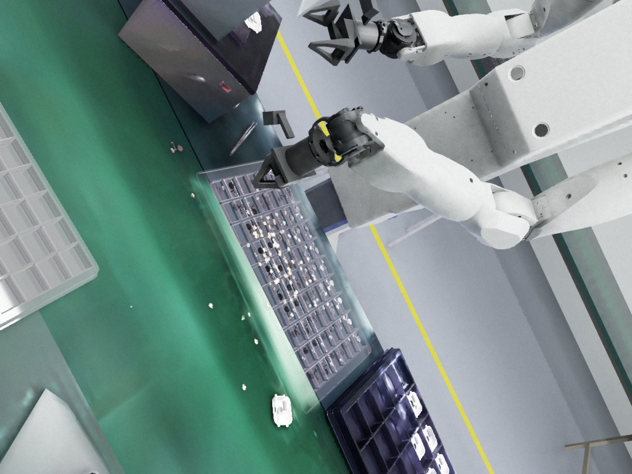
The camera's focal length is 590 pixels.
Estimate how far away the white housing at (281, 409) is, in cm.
94.8
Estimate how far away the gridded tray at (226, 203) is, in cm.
110.7
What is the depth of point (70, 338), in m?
0.728
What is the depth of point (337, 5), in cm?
120.4
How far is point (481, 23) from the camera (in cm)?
138.5
